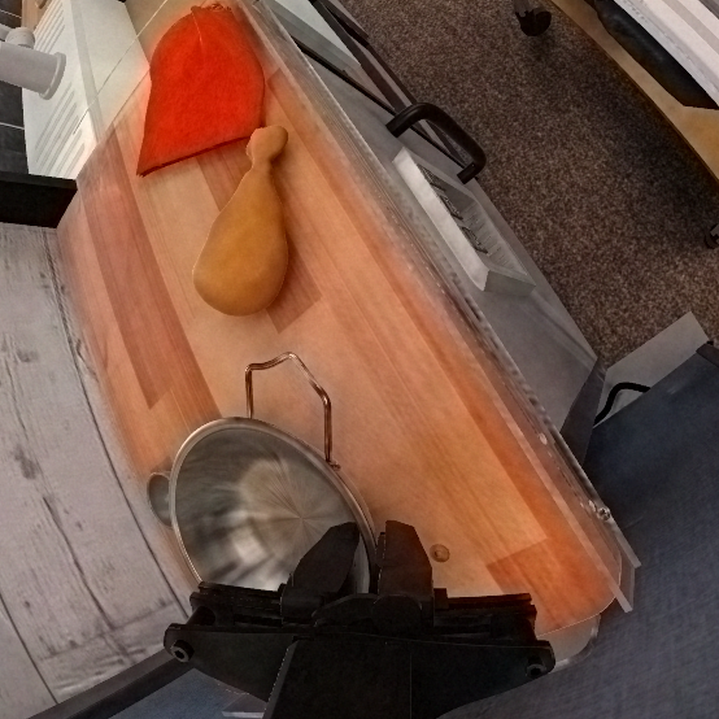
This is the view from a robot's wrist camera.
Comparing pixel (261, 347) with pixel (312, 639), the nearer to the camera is pixel (312, 639).
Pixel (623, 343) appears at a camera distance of 61cm.
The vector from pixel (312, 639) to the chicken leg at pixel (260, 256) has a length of 15cm.
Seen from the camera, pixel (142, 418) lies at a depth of 30cm.
